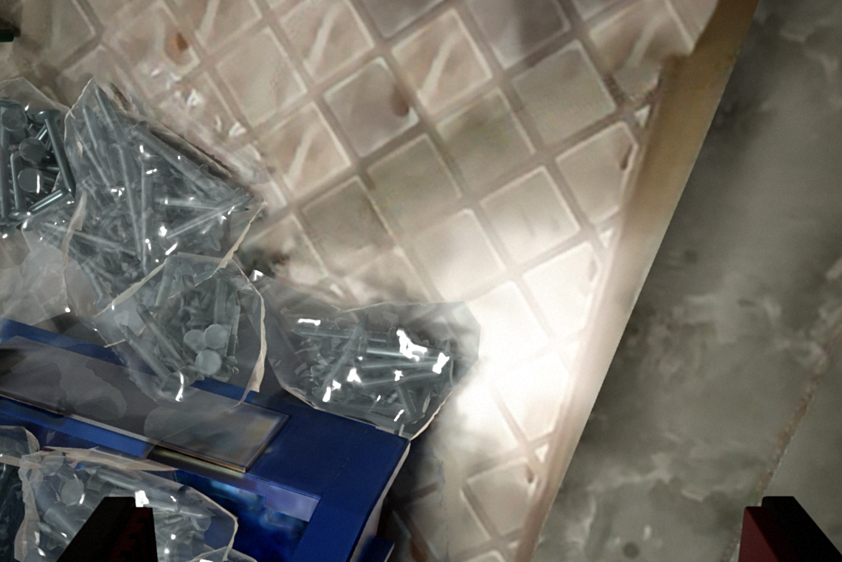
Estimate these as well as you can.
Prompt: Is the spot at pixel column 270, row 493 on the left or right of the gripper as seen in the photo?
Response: left

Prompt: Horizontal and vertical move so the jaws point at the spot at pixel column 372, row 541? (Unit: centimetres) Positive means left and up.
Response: [+2.1, -8.9]

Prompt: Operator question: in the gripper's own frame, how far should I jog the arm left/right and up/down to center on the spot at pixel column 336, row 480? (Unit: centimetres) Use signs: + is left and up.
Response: [+2.6, -3.6]

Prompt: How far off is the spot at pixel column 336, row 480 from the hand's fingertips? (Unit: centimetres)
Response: 8.4

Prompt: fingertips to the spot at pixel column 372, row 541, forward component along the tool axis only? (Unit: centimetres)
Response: 12.5

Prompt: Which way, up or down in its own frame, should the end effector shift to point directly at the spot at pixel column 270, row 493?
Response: down

